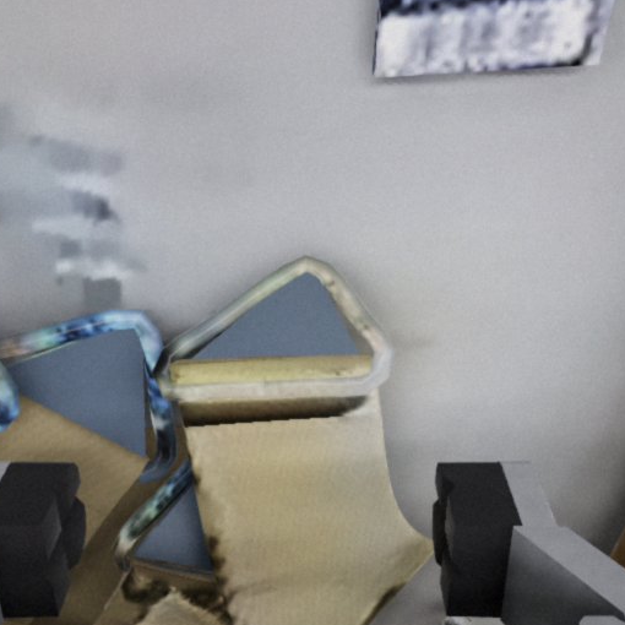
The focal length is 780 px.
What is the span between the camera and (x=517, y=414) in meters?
0.184

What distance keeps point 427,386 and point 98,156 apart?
0.086 m

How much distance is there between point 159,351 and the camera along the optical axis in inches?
6.23

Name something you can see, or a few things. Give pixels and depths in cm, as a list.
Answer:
- tan strap (257,413): 15.6 cm

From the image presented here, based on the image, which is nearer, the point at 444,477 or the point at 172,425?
the point at 444,477

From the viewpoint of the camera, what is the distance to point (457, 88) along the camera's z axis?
143 millimetres

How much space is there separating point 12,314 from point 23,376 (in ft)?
0.042

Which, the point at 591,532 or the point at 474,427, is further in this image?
the point at 591,532

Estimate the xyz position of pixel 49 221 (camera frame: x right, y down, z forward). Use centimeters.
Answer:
(-5.0, -1.7, 14.8)

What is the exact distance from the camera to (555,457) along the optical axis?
7.54 inches

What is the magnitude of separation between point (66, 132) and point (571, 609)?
11.2 centimetres

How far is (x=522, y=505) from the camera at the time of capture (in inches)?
4.52

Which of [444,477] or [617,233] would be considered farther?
[617,233]

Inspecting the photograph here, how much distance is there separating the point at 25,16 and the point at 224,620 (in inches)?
5.52

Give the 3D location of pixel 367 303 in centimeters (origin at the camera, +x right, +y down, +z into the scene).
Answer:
(1.1, -0.2, 16.4)

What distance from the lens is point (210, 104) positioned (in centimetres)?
14.0

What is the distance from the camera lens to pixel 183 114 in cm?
14.1

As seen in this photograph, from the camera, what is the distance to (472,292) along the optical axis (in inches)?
6.52
